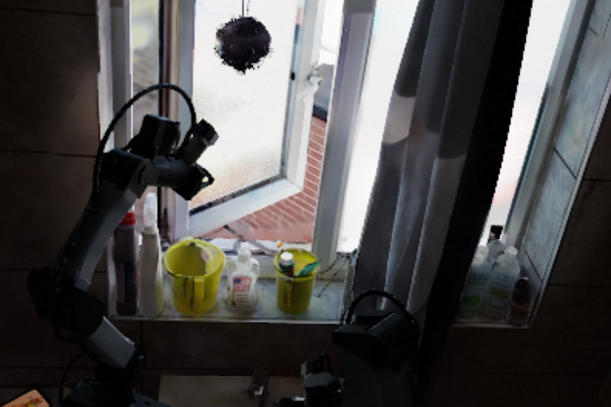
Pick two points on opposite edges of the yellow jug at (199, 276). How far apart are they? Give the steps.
Physical size ≈ 12.2 cm
Edge pixels: (167, 276), (220, 276)
Apparent size = 220 − 167 = 53 px
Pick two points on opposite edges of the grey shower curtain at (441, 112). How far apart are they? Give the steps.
Physical size ≈ 23.6 cm
Edge pixels: (390, 101), (510, 127)
Apparent size = √((510 − 390)² + (127 − 101)²) = 123 px
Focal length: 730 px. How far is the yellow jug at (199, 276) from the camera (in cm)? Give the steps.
Distance from the camera = focal length × physical size ÷ apparent size = 730 × 12.2 ÷ 53 = 168.0 cm
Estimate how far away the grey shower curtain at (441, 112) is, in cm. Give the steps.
Distance from the camera = focal length × physical size ÷ apparent size = 730 × 23.6 ÷ 123 = 140.1 cm
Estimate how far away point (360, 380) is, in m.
1.29
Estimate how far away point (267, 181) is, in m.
2.09
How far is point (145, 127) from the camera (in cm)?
129.0
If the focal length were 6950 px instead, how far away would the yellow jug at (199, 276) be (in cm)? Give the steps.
Distance from the camera = focal length × physical size ÷ apparent size = 6950 × 12.2 ÷ 53 = 1599.8 cm
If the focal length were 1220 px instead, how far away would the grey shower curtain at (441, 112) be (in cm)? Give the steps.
Distance from the camera = focal length × physical size ÷ apparent size = 1220 × 23.6 ÷ 123 = 234.1 cm
